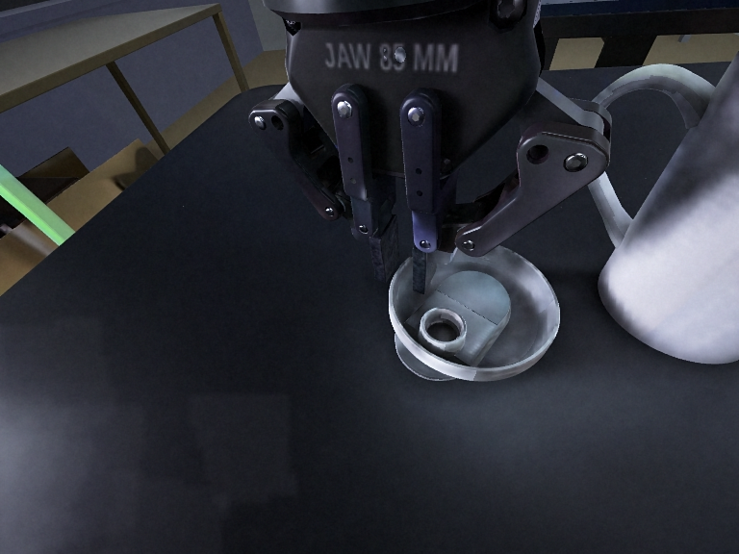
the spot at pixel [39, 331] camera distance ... 0.20 meters
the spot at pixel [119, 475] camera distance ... 0.14 meters
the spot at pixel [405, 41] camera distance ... 0.08 meters
